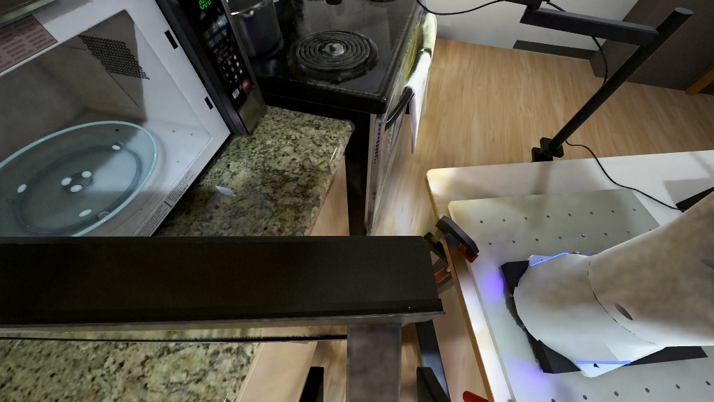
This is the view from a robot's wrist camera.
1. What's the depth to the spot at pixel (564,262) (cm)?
Seen from the camera, the spot at pixel (564,262) lies at a depth of 36.2 cm.
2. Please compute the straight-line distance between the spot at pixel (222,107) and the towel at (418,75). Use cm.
The direct distance between the spot at pixel (222,107) and the towel at (418,75) works out to 51.1 cm.
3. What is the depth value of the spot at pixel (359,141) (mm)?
In camera coordinates, the spot at pixel (359,141) has a depth of 614 mm.
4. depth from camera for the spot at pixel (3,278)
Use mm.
The spot at pixel (3,278) is at a depth of 87 mm.
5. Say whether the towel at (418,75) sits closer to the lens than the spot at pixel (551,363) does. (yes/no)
No
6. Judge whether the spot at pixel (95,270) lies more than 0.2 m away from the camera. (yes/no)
No
